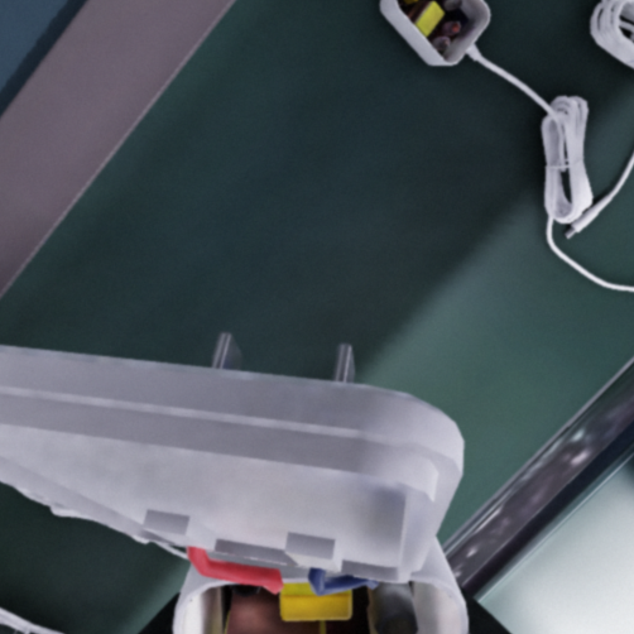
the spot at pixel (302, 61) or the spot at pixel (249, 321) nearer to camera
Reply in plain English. Looking at the spot at pixel (302, 61) and the spot at pixel (249, 321), what sits nearer the lens is the spot at pixel (302, 61).
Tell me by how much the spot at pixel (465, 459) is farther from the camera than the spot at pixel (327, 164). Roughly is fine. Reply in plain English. Along the viewing axis, the spot at pixel (465, 459) lies beyond the spot at pixel (327, 164) by 12 centimeters.
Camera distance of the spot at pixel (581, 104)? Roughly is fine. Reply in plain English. In this image, the depth of the spot at pixel (581, 104) is roughly 34 centimeters.
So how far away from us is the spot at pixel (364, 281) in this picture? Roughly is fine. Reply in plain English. In this image, the depth of the spot at pixel (364, 281) is roughly 36 centimeters.
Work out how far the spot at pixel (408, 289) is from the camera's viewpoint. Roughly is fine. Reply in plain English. The distance from the camera to the spot at pixel (408, 289) is 37 centimeters.
